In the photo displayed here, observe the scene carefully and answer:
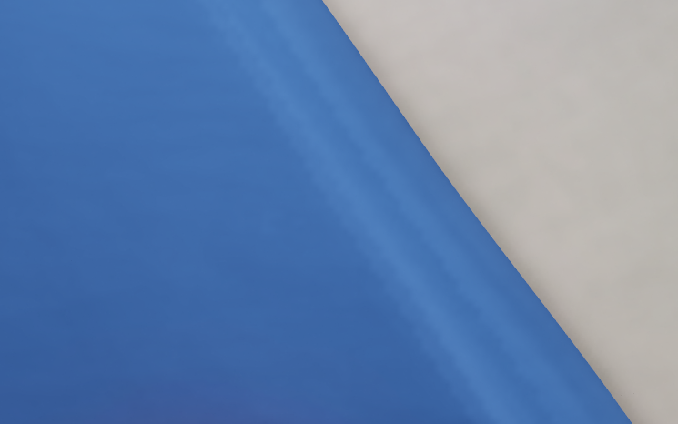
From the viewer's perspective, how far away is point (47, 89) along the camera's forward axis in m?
0.190

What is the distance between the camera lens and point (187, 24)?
0.201m

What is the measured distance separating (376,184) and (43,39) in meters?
0.098

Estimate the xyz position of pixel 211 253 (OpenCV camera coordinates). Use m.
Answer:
(-0.033, 0.011, 0.188)

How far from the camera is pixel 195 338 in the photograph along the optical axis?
184 mm

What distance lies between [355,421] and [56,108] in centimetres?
11.1

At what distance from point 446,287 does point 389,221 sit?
2.3 centimetres

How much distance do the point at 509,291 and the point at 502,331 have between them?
1.9 cm

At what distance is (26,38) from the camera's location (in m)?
0.192

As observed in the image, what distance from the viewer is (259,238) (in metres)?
0.191

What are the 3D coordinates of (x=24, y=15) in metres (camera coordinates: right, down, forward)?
(-0.085, -0.053, 0.193)

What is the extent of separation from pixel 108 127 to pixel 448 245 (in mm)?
99

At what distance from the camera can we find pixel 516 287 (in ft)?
0.749

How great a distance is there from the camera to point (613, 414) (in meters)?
0.226

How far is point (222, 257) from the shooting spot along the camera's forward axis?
0.618ft

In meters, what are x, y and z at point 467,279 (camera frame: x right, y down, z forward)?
(0.036, 0.019, 0.208)

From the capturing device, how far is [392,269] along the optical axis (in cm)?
19.6

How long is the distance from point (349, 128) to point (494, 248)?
0.211 feet
